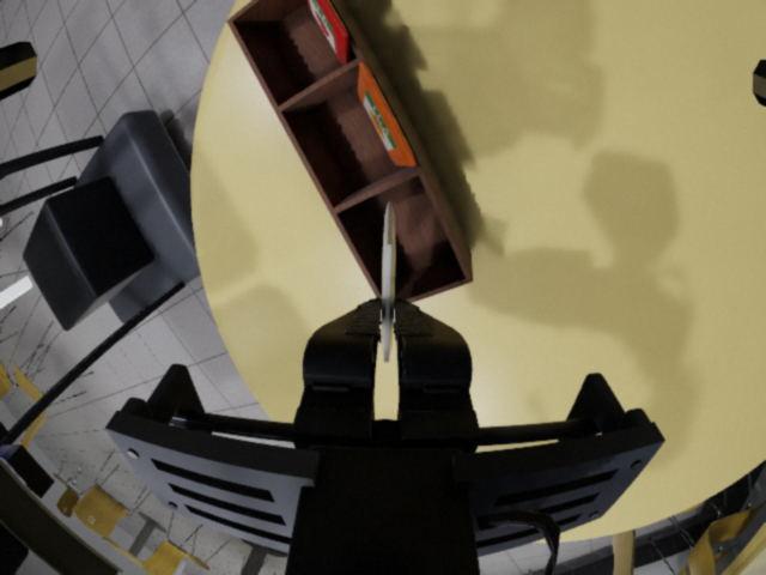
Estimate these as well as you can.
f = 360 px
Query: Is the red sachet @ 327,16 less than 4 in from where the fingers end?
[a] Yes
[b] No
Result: b
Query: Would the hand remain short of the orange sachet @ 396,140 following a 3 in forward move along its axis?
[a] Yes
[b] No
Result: b
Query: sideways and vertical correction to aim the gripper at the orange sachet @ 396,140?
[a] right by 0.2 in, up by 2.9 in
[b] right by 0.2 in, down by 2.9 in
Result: a
